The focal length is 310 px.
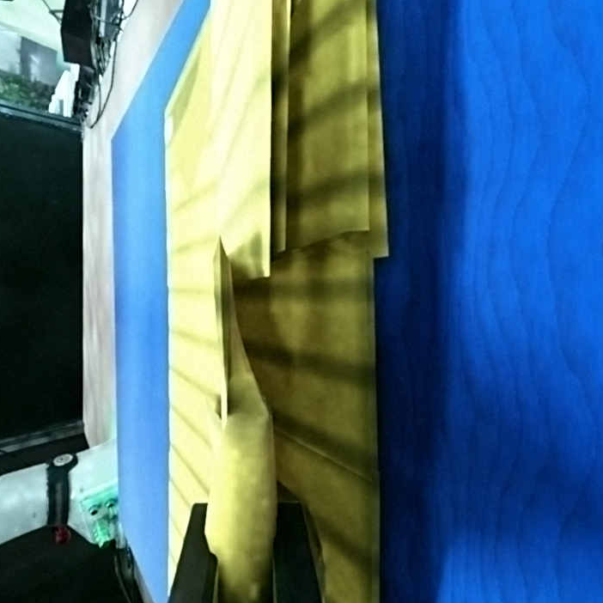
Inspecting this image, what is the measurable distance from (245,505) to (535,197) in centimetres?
8.4

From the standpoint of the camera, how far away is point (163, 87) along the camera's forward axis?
0.213 m

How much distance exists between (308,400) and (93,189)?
113.9 centimetres

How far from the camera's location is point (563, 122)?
0.069 metres

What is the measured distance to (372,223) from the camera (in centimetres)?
9.4

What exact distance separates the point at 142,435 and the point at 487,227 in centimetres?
30.9

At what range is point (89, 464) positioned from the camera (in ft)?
1.951

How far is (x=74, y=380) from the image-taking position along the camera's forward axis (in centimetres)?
114.2

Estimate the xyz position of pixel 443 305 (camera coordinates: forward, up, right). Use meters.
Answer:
(0.086, -0.001, 0.034)

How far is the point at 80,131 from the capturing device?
1010mm

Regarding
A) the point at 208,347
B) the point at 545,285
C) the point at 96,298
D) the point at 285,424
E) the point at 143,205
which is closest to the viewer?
the point at 545,285

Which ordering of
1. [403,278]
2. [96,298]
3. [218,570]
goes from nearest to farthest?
1. [218,570]
2. [403,278]
3. [96,298]

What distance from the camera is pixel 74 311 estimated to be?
111.2 cm

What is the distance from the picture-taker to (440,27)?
0.271ft

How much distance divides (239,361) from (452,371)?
0.176 ft

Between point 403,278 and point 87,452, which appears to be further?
point 87,452

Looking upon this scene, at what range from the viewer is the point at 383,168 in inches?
3.63

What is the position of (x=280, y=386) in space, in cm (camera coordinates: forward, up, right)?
(12.5, -3.4, -1.1)

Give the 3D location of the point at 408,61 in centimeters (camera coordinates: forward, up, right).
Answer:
(8.8, 6.7, 2.8)

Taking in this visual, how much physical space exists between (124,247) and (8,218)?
109.5cm

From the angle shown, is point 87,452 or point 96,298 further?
point 96,298

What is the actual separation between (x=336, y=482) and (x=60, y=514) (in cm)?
73.7
